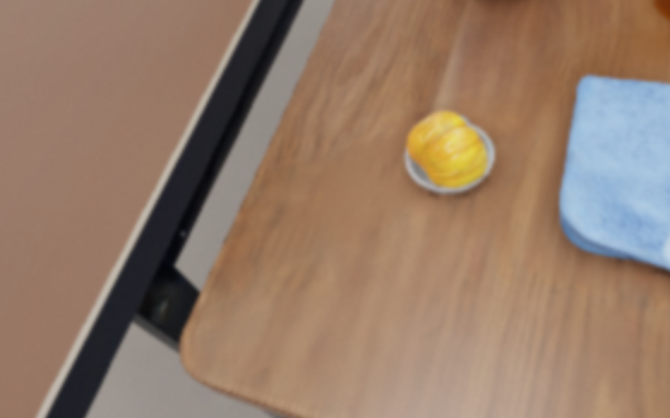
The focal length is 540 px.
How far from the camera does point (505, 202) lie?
1.297 feet

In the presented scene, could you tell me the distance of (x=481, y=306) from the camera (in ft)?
1.179

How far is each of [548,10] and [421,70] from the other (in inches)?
4.70

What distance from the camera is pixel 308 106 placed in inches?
18.88

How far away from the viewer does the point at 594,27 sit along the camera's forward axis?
1.521ft

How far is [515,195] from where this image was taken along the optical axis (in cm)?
39.7

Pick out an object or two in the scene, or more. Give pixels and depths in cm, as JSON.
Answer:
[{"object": "yellow orange squash", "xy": [443, 159], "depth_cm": 38.6}]

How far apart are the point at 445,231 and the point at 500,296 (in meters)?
0.059

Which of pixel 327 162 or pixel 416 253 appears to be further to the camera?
pixel 327 162

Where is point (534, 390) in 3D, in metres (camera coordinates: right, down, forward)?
(0.118, 0.108, 0.328)

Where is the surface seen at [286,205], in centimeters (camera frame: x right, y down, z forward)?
(-3.8, -0.2, 42.9)

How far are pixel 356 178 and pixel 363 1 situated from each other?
0.209 meters

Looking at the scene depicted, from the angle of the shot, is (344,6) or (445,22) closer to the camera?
(445,22)

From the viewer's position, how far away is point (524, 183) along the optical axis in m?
0.401

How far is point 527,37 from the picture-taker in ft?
1.549

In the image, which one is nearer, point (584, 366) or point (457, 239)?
point (584, 366)

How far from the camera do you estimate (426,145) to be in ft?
1.299

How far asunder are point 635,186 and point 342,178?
7.85 inches
